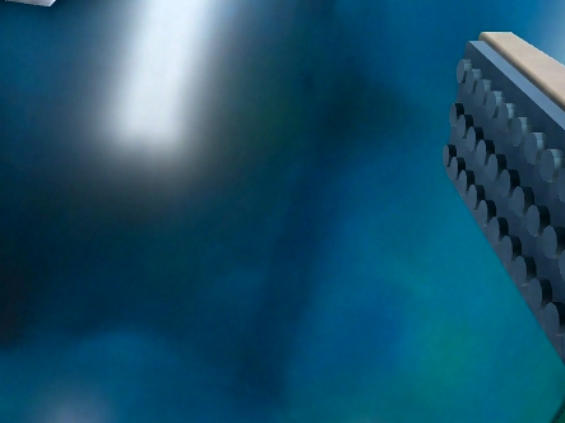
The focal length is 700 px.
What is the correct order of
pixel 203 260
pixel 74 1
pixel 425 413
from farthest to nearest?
pixel 425 413, pixel 203 260, pixel 74 1

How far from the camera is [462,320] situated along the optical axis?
0.651 feet

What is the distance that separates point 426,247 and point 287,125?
0.051 m

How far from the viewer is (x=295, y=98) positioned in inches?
6.52

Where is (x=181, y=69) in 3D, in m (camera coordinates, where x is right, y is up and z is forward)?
(-0.023, 0.032, 0.160)

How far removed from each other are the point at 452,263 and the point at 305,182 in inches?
1.86

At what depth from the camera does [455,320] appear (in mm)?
198

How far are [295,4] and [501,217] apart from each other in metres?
0.092

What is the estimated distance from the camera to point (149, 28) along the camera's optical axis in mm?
155

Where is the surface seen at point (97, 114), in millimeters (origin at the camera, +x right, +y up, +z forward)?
(-43, 23, 162)

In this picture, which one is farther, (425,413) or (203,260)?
(425,413)

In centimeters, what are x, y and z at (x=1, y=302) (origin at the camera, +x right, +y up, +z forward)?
(-7.3, -2.4, 18.0)

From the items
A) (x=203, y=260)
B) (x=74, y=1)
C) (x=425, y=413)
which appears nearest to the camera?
(x=74, y=1)

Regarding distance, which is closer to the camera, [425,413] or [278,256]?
[278,256]

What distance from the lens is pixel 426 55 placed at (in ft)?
0.541

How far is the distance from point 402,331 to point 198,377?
0.059m

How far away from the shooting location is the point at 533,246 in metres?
0.073

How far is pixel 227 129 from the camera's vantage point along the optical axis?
167 mm

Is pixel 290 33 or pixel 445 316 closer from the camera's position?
pixel 290 33

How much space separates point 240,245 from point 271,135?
0.100 ft

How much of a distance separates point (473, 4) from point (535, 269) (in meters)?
0.105

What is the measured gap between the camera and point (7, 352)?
18.7 centimetres

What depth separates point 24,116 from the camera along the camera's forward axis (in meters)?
0.160
